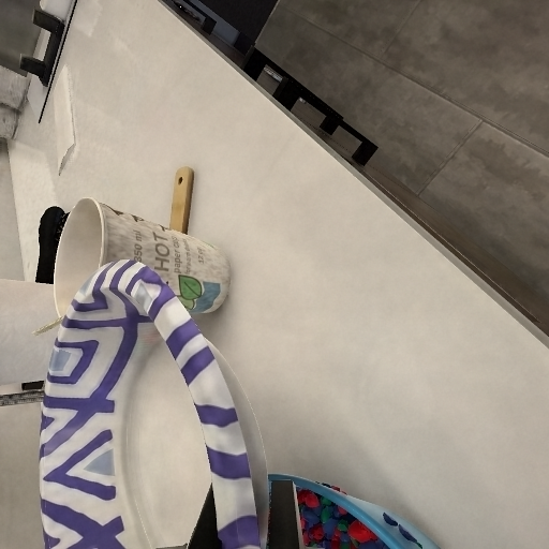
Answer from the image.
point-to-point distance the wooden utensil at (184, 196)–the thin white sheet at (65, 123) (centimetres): 48.4
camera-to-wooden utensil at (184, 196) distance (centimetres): 37.2
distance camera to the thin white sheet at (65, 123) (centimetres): 69.4
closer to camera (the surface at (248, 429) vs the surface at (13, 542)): surface at (248, 429)
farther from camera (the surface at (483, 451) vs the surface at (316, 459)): surface at (316, 459)
